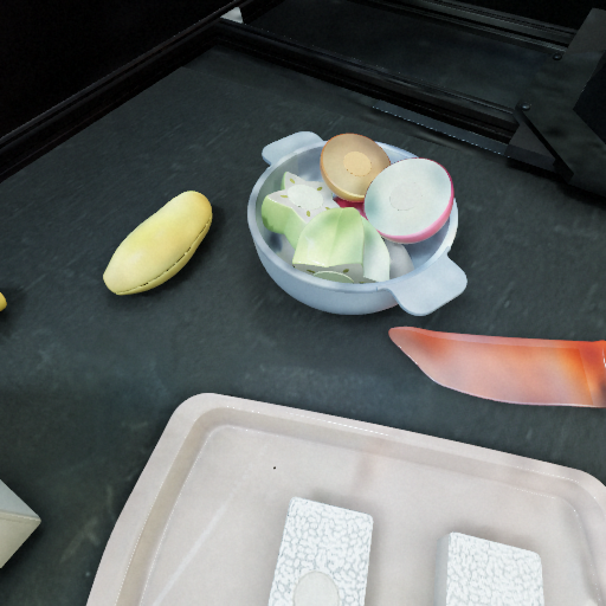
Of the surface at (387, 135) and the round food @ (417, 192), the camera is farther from the surface at (387, 135).
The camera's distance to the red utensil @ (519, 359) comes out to 245 mm.
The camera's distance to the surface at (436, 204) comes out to 226 mm.
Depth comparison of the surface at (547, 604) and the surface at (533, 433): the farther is the surface at (533, 433).
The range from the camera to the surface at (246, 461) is 216 mm.
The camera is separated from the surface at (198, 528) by 200 mm.
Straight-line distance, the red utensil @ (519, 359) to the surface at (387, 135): 223 mm.
